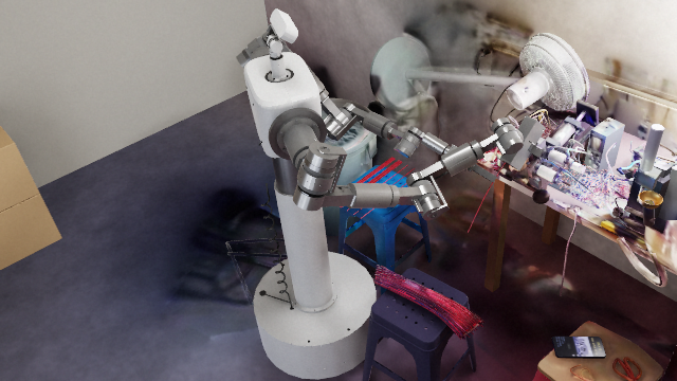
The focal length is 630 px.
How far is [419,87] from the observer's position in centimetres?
322.7

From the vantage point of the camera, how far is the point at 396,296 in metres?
2.331

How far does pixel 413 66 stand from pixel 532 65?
0.802 m

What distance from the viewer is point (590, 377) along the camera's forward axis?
198.4 centimetres

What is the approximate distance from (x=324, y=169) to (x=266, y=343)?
45.63 inches

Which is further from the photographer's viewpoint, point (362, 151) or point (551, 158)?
point (362, 151)

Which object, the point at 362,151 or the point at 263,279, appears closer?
the point at 263,279

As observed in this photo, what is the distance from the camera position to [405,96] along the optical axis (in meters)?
3.192

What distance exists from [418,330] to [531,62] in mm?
1140

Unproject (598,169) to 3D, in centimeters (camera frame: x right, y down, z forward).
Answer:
(94.4, -7.5, 228.0)

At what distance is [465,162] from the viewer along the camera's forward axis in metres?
1.910

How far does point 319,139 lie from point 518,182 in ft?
2.640

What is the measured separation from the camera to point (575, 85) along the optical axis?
2355mm

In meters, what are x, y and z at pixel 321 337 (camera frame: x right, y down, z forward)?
(-0.067, 0.566, 2.426)

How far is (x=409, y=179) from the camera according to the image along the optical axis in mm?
1949

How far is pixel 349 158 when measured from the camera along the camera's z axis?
2895mm

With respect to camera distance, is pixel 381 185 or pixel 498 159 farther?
pixel 498 159
